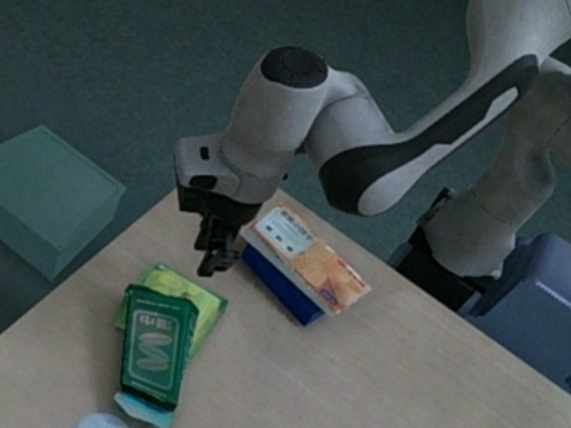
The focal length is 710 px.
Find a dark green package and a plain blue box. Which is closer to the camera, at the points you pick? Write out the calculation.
Dark green package: pixel (150, 397), depth ≈ 92.1 cm
Plain blue box: pixel (252, 256), depth ≈ 115.4 cm
Depths: 92.1 < 115.4
Answer: dark green package
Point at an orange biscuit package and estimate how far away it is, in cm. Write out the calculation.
Location: (301, 248)
Opposite edges: (260, 216), (350, 304)
Size in pixels = sqrt((350 - 260)^2 + (304 - 216)^2) = 126 px
True size ≈ 20.2 cm
Distance = focal length * true size / size in pixels = 710 * 20.2 / 126 = 113.8 cm
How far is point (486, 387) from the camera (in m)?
1.174
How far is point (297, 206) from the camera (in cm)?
130.2
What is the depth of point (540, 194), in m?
1.176
